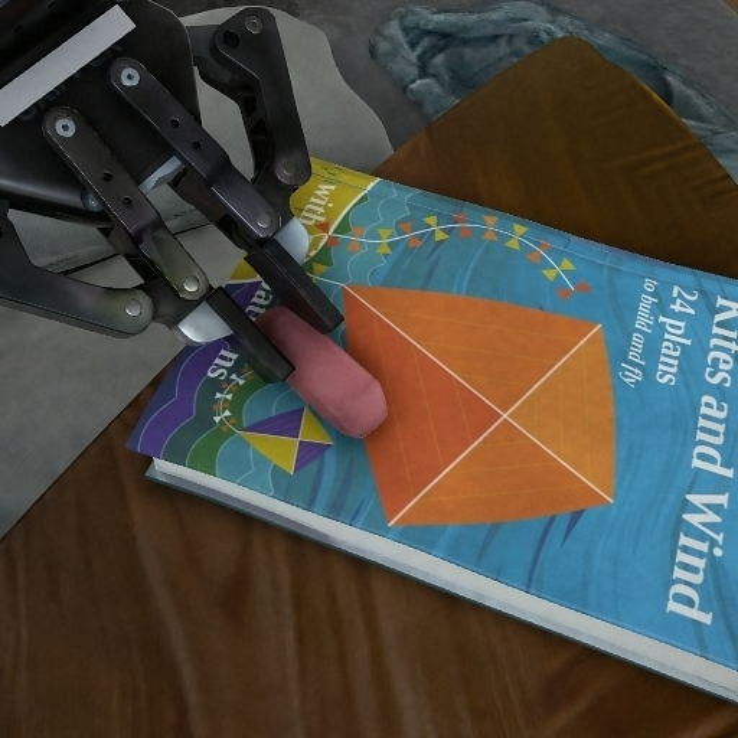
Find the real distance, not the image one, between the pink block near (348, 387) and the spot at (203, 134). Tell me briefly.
It comes to 9.3 cm.
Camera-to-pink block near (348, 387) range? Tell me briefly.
Roughly 26.2 cm from the viewpoint.
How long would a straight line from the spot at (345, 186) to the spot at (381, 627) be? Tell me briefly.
Just about 18.5 cm.
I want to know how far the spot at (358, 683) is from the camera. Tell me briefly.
That's 25.6 cm.
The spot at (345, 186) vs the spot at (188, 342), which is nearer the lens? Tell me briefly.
The closer one is the spot at (188, 342).
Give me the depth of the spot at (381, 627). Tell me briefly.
I'd estimate 26.6 cm.
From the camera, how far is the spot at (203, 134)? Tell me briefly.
About 23.9 cm from the camera.
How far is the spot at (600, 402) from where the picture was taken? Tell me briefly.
28.2 cm.
